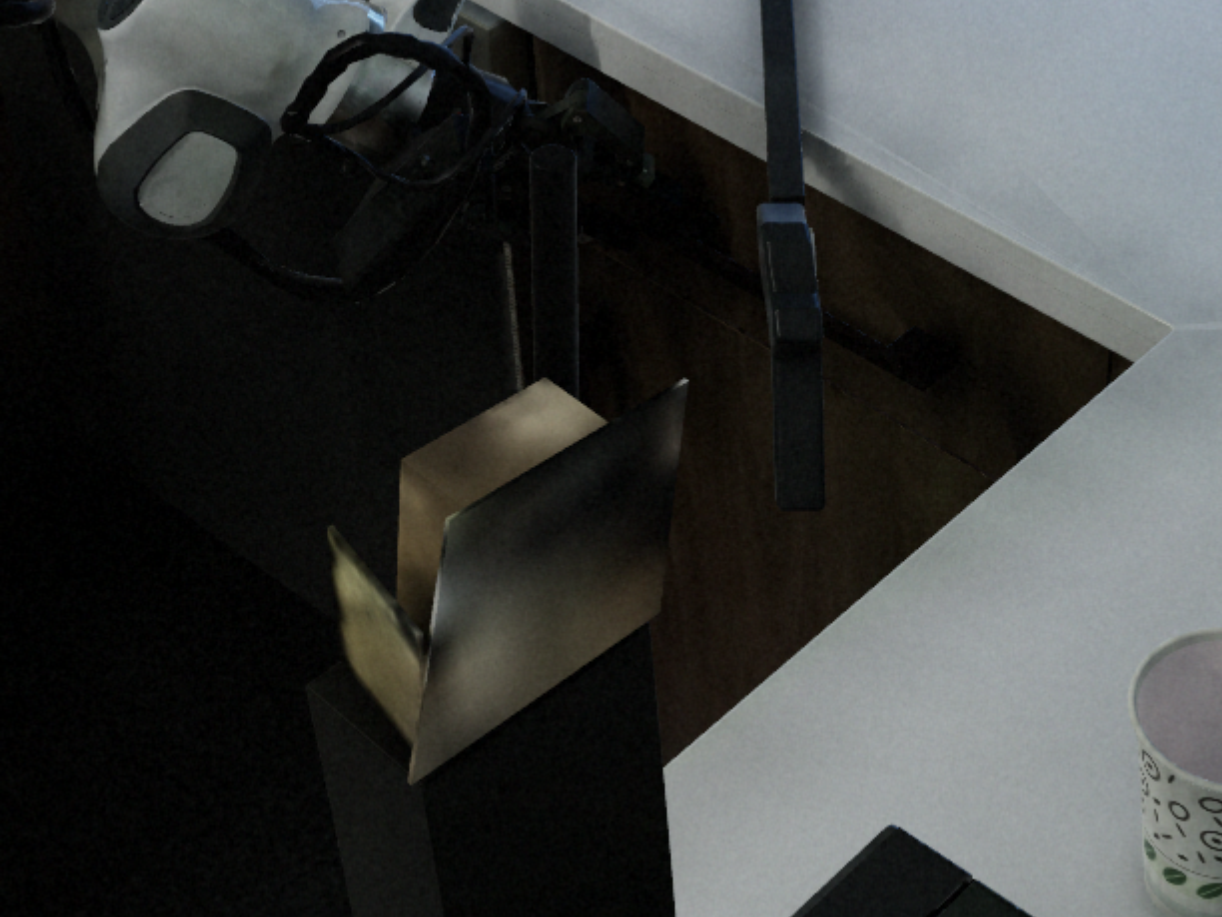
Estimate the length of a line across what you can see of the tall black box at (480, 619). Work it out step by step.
Physical size ≈ 8.3 cm
Edges: (335, 618), (648, 621)
Apparent size = sqrt((648 - 335)^2 + (621 - 618)^2) = 313 px
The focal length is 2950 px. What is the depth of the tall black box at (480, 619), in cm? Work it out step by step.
Depth = focal length * physical size / apparent size = 2950 * 8.3 / 313 = 78.2 cm
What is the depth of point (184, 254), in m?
2.25
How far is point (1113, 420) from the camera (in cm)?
149.0
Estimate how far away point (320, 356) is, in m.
2.19
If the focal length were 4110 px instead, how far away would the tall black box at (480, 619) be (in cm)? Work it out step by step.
Depth = focal length * physical size / apparent size = 4110 * 8.3 / 313 = 109.0 cm
